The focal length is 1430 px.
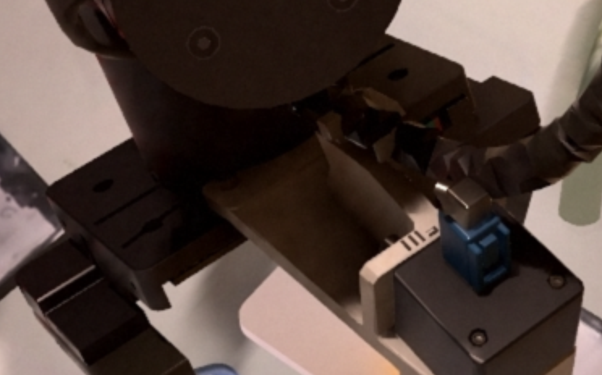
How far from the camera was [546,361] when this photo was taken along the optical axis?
304mm

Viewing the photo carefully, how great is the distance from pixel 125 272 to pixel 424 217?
0.081 m

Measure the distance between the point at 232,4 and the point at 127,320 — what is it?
131mm

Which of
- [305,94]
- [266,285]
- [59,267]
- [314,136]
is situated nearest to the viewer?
[305,94]

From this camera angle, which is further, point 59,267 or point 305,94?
point 59,267

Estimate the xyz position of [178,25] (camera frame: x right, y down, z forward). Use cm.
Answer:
(-2.1, -2.8, 25.1)

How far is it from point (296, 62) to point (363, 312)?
73 mm

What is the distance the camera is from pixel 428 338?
0.983 ft

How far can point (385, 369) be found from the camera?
505 millimetres

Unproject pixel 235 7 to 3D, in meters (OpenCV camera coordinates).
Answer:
(-0.012, -0.032, 0.253)

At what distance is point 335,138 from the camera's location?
317 mm

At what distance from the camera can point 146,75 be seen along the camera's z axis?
1.110ft

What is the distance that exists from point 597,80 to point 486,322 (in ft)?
0.219

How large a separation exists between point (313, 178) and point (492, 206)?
0.052 meters

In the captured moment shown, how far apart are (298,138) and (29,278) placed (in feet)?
0.286

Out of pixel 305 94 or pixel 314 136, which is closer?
pixel 305 94

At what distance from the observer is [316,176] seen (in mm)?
340

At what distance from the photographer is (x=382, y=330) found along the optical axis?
0.316 meters

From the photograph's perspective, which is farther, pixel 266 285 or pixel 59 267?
pixel 266 285

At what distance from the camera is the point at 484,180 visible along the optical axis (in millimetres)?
278

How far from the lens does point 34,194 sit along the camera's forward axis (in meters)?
0.549

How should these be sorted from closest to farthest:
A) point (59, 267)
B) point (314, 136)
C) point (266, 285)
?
point (314, 136) < point (59, 267) < point (266, 285)

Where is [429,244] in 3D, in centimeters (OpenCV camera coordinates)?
(2.7, 1.2, 30.1)
